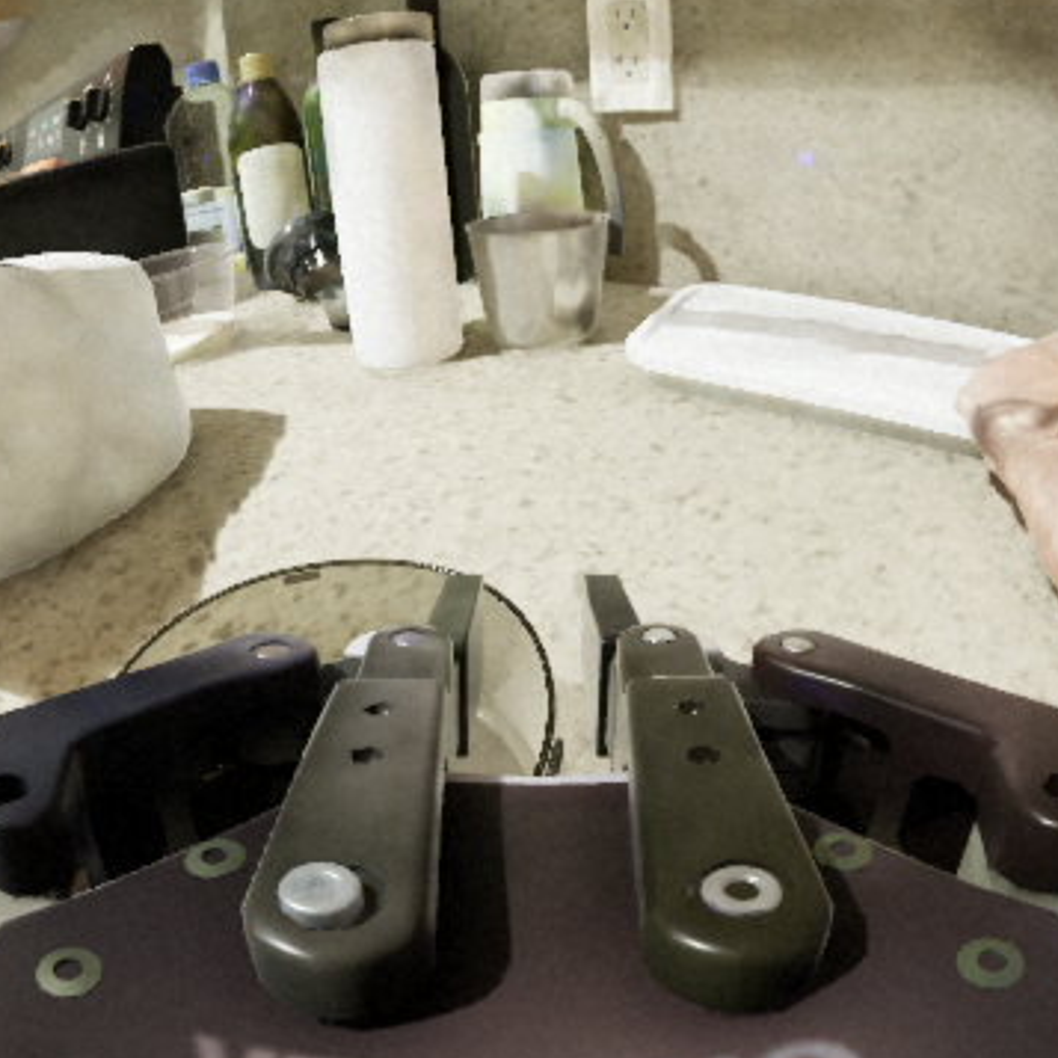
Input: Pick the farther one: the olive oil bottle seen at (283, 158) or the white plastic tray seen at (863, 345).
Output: The olive oil bottle.
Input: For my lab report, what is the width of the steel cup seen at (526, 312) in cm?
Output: Around 7.9 centimeters.
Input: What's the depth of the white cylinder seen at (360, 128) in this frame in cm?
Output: Around 35.6 centimeters.
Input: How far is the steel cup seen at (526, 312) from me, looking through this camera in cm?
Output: Around 42.0 centimeters.
